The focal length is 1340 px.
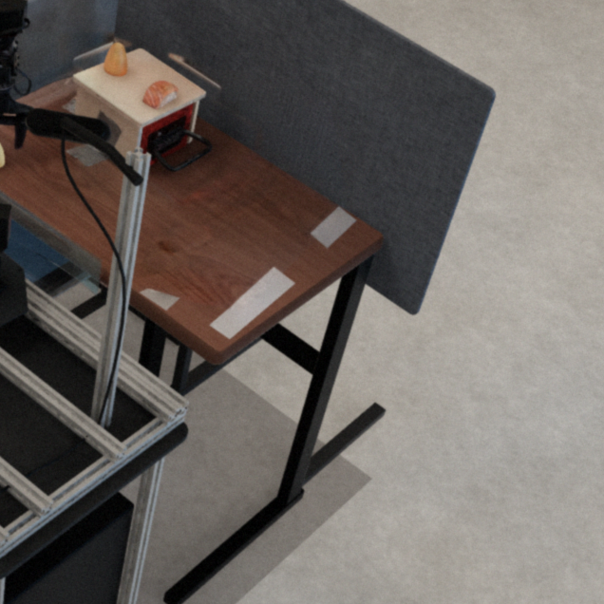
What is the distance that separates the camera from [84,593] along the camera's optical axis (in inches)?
71.74

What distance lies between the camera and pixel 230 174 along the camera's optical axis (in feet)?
6.746

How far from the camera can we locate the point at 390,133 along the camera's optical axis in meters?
1.935

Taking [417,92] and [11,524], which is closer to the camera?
[11,524]

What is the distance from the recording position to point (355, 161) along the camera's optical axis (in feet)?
6.567

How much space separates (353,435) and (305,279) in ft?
2.383

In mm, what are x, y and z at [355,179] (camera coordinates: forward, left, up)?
(2017, -81, 185)

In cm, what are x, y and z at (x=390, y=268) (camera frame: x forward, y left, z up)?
(205.5, -13.7, 5.2)

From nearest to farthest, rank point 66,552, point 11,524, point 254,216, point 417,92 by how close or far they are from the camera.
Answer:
point 11,524 < point 66,552 < point 417,92 < point 254,216

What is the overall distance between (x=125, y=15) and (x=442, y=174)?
61.8cm

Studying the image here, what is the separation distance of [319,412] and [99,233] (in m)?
0.557

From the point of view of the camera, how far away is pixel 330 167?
2040mm

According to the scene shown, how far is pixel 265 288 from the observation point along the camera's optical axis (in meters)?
1.880

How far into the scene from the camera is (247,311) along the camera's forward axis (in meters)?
1.837

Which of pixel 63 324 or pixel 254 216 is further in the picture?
pixel 254 216

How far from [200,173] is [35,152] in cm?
24.8

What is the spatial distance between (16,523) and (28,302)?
0.351m

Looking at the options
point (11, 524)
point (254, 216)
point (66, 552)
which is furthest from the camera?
point (254, 216)

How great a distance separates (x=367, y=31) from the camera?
187.9 cm

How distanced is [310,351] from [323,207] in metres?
0.276

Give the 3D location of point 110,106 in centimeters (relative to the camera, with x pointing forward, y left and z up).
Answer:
(196.2, 28.0, 28.5)

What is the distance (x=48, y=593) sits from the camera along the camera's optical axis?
172.3 centimetres
